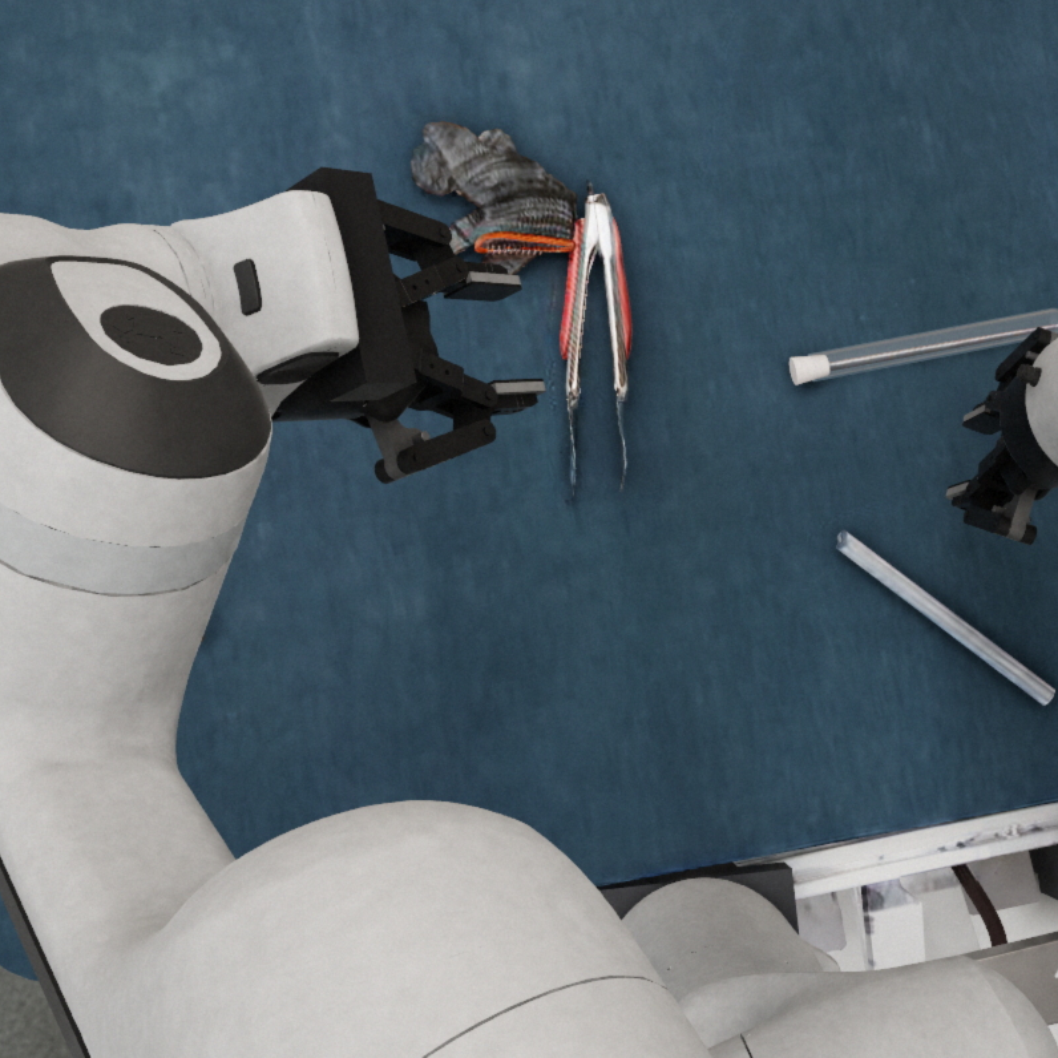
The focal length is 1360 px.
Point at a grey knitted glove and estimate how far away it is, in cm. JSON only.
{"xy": [503, 192], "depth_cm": 100.0}
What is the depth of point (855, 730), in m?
0.963
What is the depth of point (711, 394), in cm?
100.5
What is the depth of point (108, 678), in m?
0.442
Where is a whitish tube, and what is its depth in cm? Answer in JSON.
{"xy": [958, 626], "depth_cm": 97.0}
